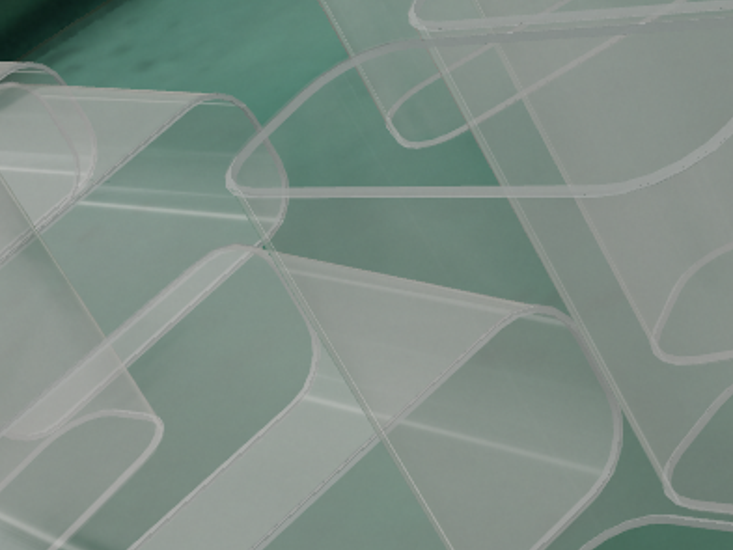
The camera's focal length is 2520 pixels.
1. For this image, determine the depth of the spot at pixel (56, 17). Use m. Roughly is fine. Answer in a sentence.
From the lens, the spot at pixel (56, 17) is about 0.34 meters away.
2. Has the spot at pixel (96, 4) got more than 0.4 meters of space between it and the camera?
no
3. What is the depth value of the spot at pixel (2, 21)? Use m. Roughly is fine. Answer in a sentence.
The camera is separated from the spot at pixel (2, 21) by 0.34 meters.
4. the camera and the spot at pixel (68, 25) more than 0.1 meters apart?
yes
